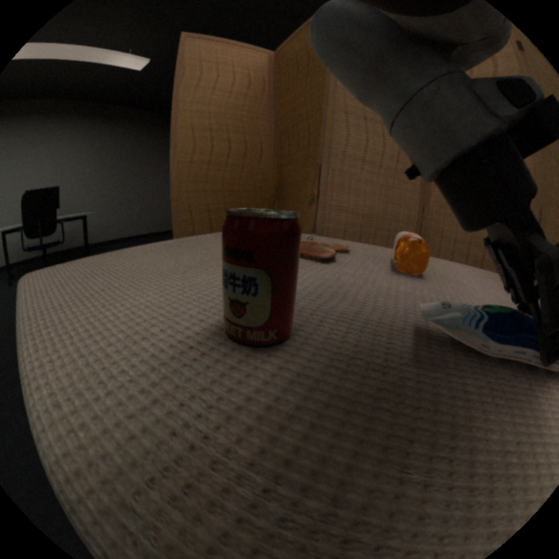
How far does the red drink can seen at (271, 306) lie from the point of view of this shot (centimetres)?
14.6 centimetres
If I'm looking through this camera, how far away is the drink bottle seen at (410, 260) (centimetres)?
35.6 centimetres
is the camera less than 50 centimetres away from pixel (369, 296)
Yes
